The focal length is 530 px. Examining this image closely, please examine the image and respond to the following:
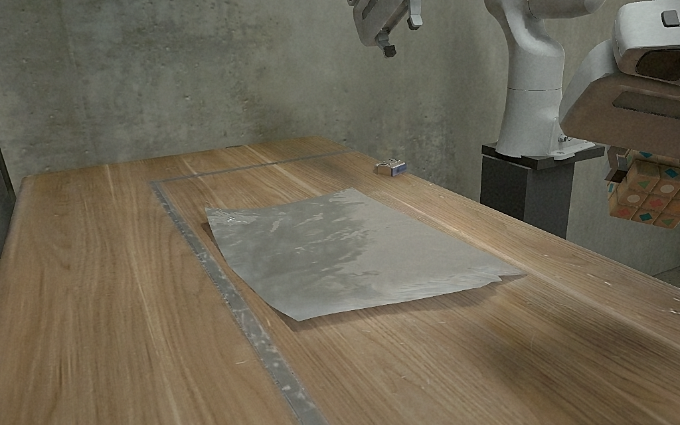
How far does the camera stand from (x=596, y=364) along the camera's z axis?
493mm

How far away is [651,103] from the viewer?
0.402 meters

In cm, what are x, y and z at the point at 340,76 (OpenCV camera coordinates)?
(0.1, -38.2, 148.1)

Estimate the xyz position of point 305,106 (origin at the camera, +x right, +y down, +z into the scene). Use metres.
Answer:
(-0.094, -0.292, 1.461)

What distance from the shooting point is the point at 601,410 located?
17.18 inches

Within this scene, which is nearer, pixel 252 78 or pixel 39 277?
pixel 39 277

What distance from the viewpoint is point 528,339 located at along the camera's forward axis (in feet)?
1.755

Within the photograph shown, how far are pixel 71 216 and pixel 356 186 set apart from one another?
52.0cm

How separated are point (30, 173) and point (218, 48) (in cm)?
52.5

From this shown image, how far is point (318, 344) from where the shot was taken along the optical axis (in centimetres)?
54.0

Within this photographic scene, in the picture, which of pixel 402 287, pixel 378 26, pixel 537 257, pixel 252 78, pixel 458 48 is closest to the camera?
pixel 402 287

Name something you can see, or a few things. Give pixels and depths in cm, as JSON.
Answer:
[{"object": "shiny silver sheet", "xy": [348, 245], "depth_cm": 76.6}]

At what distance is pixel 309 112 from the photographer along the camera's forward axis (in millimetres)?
1470

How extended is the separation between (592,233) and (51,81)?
198.1 cm

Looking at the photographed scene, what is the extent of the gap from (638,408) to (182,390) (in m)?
0.392

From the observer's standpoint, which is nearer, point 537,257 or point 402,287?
point 402,287

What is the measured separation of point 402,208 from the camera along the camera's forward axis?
2.970ft

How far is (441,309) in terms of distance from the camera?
594mm
